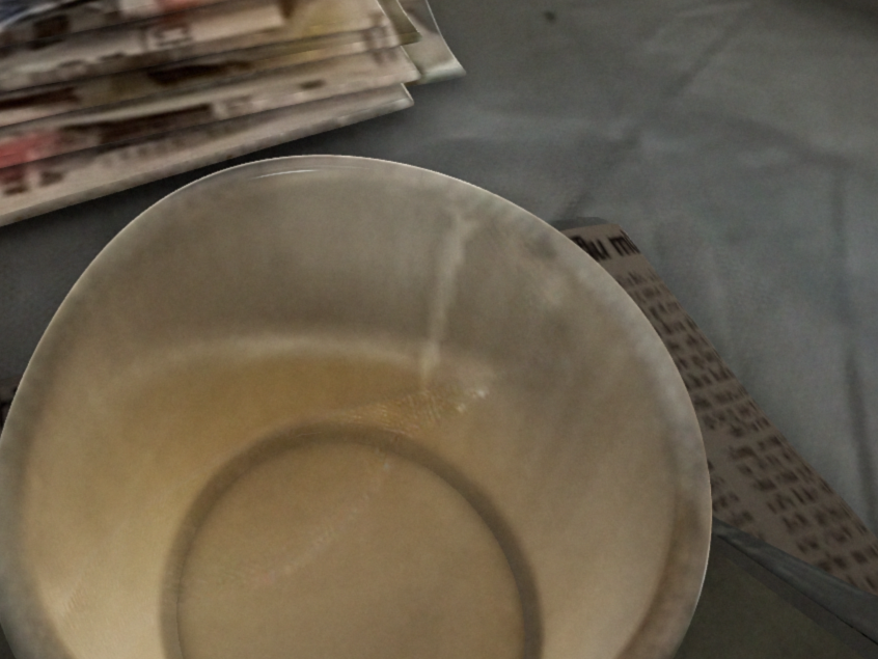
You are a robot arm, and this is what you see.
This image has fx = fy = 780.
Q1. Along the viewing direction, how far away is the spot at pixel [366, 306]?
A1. 12 cm

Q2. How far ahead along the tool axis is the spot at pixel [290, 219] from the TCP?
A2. 2 cm

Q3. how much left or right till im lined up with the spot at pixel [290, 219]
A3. 1 cm left

